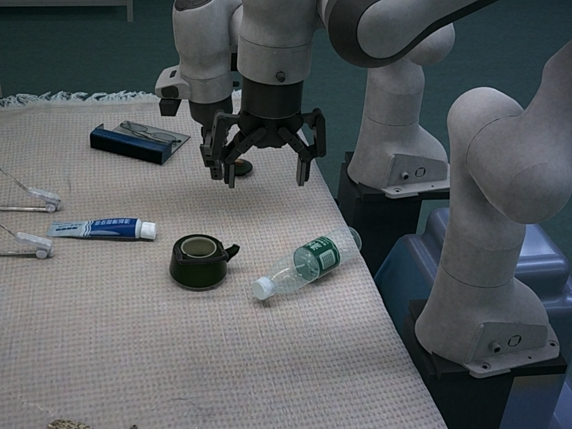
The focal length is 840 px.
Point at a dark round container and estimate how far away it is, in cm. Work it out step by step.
Location: (195, 262)
Endpoints: (172, 253), (227, 270)
Span in the image = sqrt((227 - 172)^2 + (270 - 253)^2) = 58 px
True span ≈ 9.8 cm
Depth = focal length * true span / span in the image = 840 * 9.8 / 58 = 141.9 cm
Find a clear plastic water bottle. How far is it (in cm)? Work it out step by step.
Location: (317, 251)
Endpoints: (306, 243), (323, 275)
Span in the image = sqrt((323 - 306)^2 + (275 - 243)^2) = 36 px
True span ≈ 6.1 cm
Depth = focal length * true span / span in the image = 840 * 6.1 / 36 = 142.3 cm
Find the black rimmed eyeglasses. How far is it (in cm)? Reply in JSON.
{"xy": [127, 127], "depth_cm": 180.4}
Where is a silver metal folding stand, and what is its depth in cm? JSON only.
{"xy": [33, 240], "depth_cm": 140.8}
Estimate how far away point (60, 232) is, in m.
1.49
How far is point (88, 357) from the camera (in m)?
1.24
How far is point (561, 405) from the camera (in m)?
1.84
